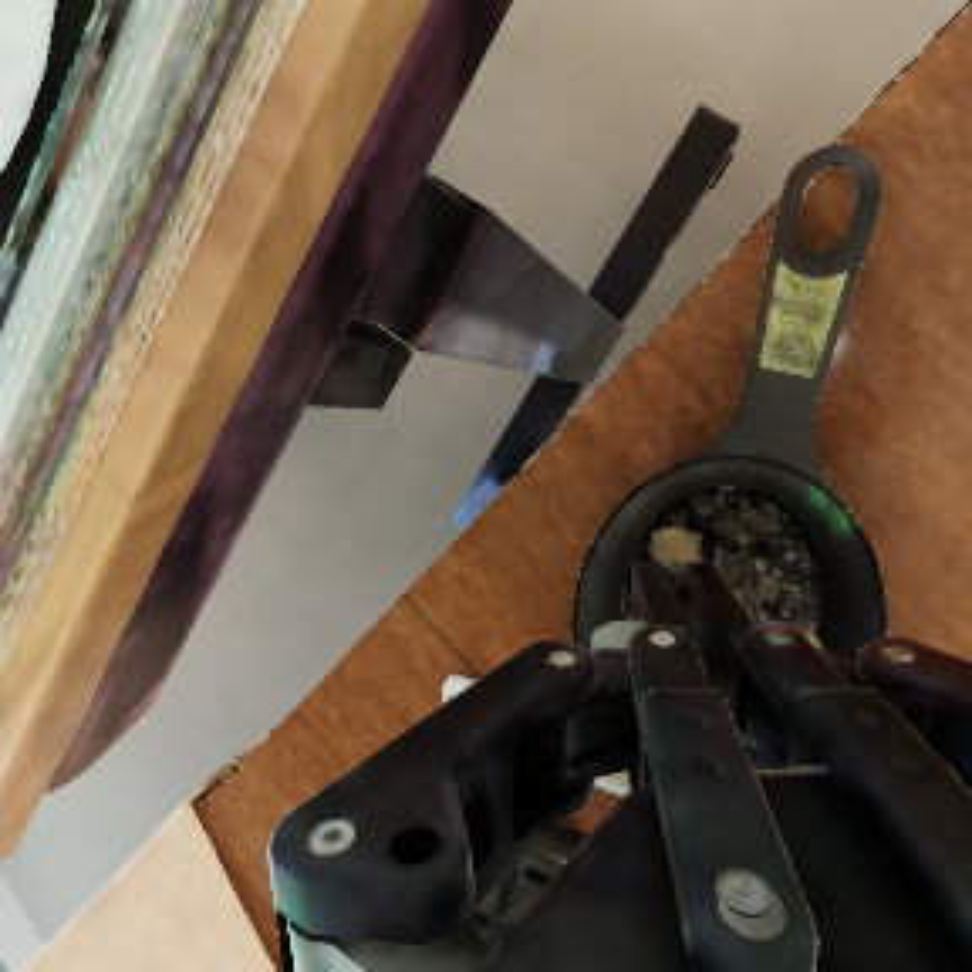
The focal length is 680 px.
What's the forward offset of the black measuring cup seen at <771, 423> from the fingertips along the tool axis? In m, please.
0.020
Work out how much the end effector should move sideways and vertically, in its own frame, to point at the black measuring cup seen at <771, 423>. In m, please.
right by 0.028, up by 0.040
